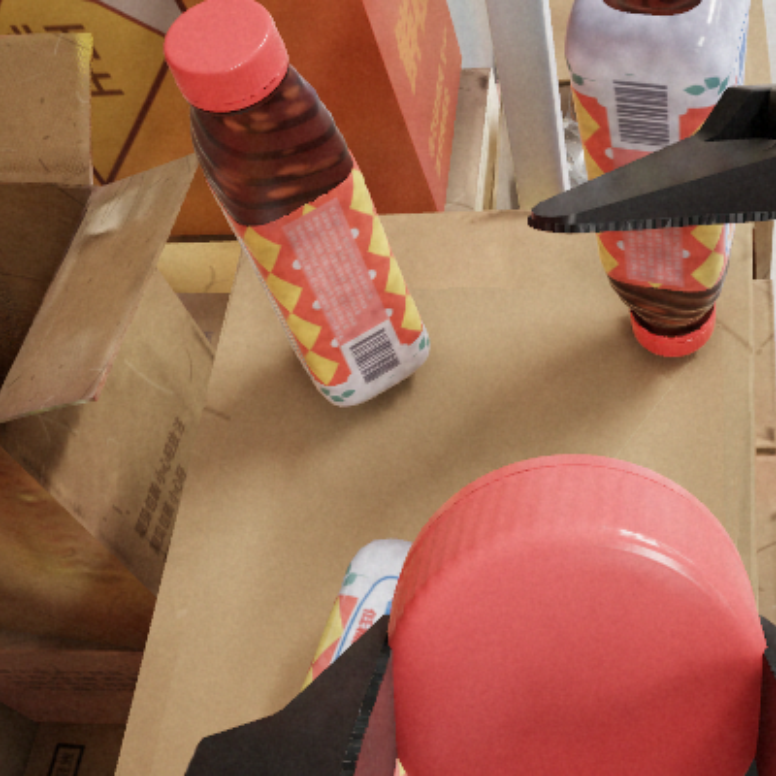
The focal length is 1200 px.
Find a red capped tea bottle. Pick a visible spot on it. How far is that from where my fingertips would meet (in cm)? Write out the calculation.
Where the fingertips would meet: pixel (572, 633), depth ≈ 13.2 cm
Red capped tea bottle: pixel (330, 272), depth ≈ 48.8 cm
Ahead = object depth - fingertip depth = 48.8 - 13.2 = 35.6 cm
Right of the fingertips ≈ -8.6 cm
Down from the fingertips ≈ -7.4 cm
Total distance = √(ahead² + right² + down²) = √(35.6² + (-8.6)² + (-7.4)²) = 37.4 cm
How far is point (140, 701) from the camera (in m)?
0.51
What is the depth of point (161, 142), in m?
1.05
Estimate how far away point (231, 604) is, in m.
0.53
